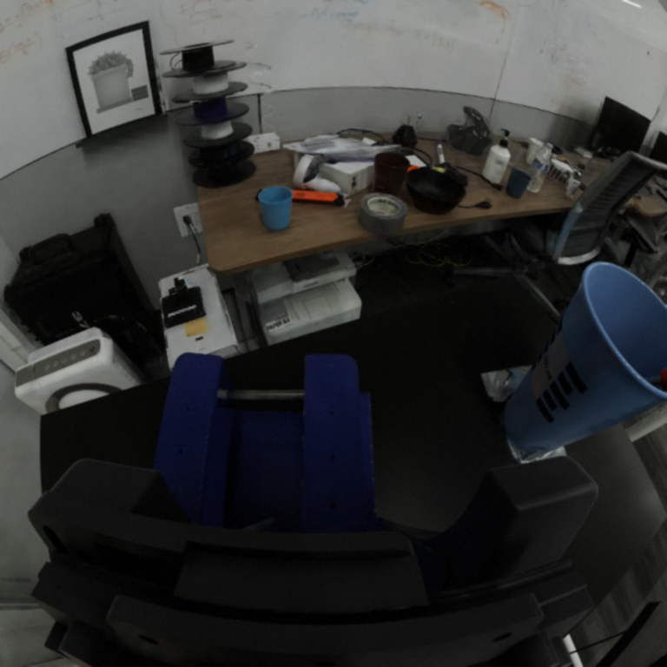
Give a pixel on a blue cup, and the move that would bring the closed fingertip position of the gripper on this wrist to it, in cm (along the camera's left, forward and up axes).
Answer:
(566,398), offset (-13.4, 1.2, 5.5)

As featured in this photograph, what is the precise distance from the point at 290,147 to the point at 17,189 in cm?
99.8

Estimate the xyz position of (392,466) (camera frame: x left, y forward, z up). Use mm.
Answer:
(-40, 213, -91)

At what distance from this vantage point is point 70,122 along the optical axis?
674mm

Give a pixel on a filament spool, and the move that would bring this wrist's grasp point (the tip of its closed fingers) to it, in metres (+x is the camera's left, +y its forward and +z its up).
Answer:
(217, 135), offset (0.311, 0.618, 0.630)

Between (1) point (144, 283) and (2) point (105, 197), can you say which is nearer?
(2) point (105, 197)

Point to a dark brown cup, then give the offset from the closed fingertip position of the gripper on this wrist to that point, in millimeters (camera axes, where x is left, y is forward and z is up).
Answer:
[398,166], offset (-176, 662, 537)

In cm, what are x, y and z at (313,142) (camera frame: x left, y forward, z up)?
(6.0, 87.0, 55.9)

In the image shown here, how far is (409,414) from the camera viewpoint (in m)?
0.236

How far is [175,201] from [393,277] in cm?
110.4

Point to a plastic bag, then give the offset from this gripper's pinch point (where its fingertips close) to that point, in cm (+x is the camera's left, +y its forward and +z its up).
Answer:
(338, 147), offset (-1.7, 70.4, 61.9)

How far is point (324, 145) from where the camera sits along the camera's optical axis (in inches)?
33.25

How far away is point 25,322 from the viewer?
0.872 metres

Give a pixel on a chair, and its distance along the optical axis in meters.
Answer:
(568, 243), 1.047 meters

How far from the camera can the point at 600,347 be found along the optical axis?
0.399 ft

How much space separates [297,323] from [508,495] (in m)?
1.215

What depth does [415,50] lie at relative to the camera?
0.914 meters

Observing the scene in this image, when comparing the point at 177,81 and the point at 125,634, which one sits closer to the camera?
the point at 125,634

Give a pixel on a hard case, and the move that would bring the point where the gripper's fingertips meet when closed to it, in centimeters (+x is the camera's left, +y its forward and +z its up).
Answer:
(95,283), offset (81.5, 79.6, 26.3)

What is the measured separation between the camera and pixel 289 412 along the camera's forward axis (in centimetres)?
23.1

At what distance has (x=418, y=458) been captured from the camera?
0.217 m

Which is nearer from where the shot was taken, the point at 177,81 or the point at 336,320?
the point at 177,81

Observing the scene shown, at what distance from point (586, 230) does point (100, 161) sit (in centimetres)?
181.3
